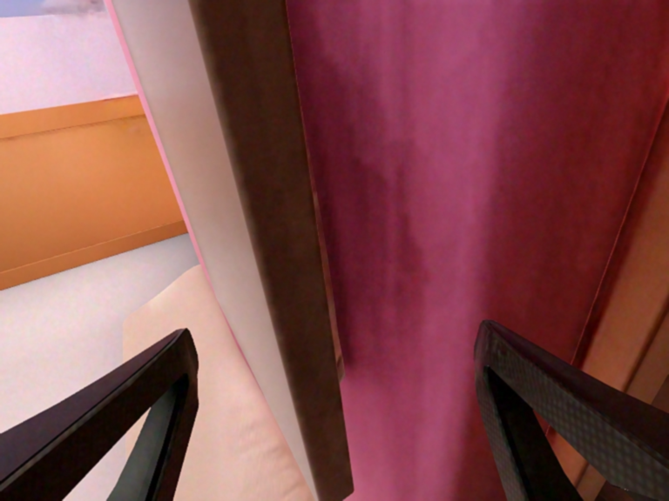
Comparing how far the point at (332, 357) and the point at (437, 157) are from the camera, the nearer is the point at (332, 357).
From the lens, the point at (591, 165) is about 0.172 meters away.
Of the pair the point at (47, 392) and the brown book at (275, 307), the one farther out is the point at (47, 392).
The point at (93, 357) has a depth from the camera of 1.488 meters.
